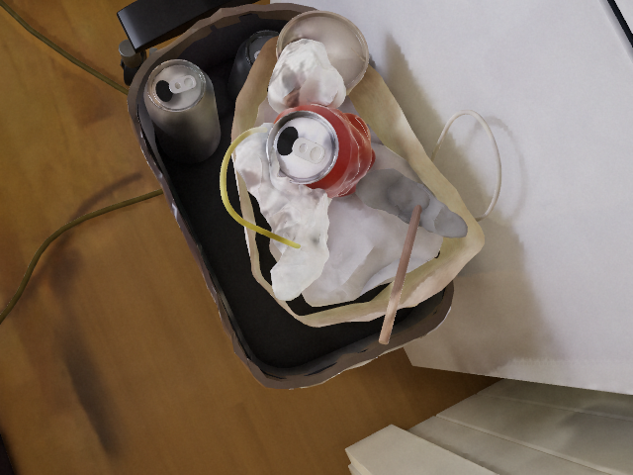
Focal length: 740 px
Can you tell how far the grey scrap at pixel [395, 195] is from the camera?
57.2 centimetres
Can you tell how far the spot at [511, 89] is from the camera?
50.7 centimetres
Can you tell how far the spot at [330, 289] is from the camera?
61.3 centimetres
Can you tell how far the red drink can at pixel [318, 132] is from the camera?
54.3 centimetres
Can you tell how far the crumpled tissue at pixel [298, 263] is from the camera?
51.0 centimetres
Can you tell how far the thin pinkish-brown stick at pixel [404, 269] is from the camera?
55.0 centimetres
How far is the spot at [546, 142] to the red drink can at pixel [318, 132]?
16.0 centimetres
